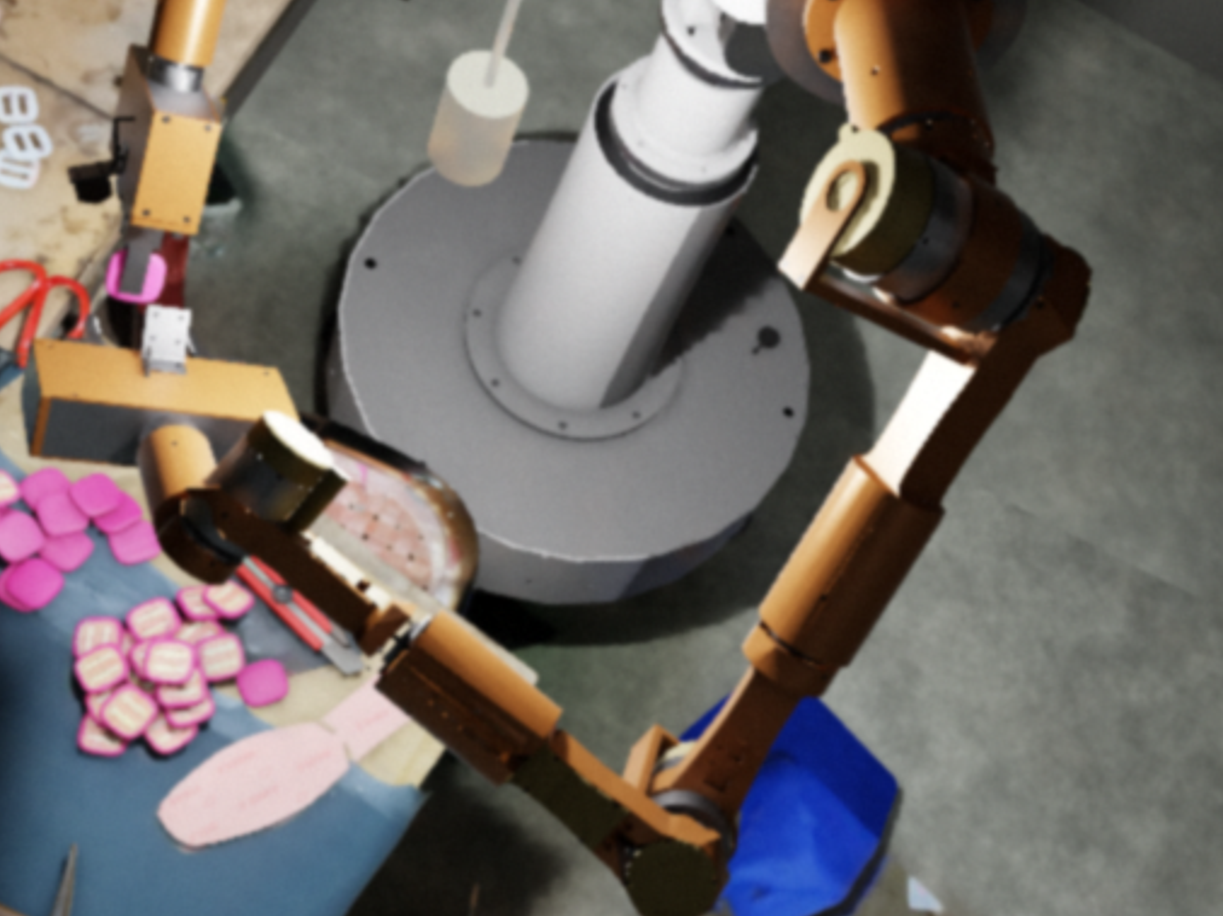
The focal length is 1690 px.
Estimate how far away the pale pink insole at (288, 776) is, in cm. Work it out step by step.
Physical span ≈ 7.6 cm
Edge pixels: (265, 730), (304, 806)
Apparent span = √((304 − 265)² + (806 − 730)²) = 85 px
Distance = focal length × physical span ÷ apparent span = 1690 × 7.6 ÷ 85 = 151.1 cm
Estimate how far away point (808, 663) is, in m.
1.026
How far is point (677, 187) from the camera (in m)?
1.532
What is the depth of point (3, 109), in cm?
159.2
